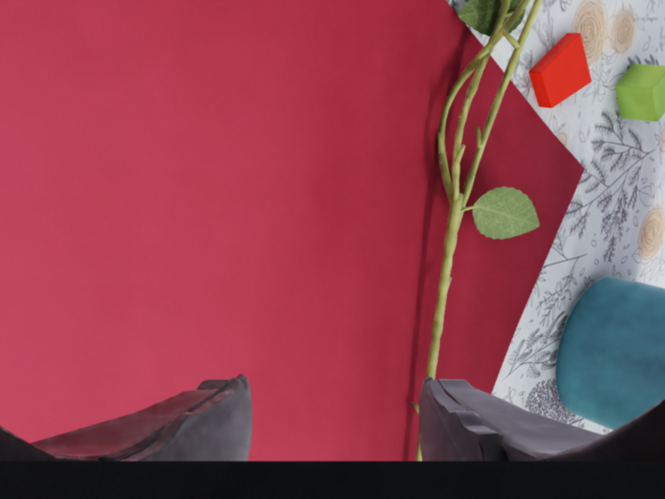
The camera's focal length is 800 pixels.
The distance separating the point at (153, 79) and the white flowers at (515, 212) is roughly 8 inches.
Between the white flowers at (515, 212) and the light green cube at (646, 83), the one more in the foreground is the white flowers.
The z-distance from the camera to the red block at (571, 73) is 17 inches.
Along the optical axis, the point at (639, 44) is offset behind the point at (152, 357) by 8 inches.
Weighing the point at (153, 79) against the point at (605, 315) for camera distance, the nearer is the point at (153, 79).
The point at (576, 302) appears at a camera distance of 20 inches.
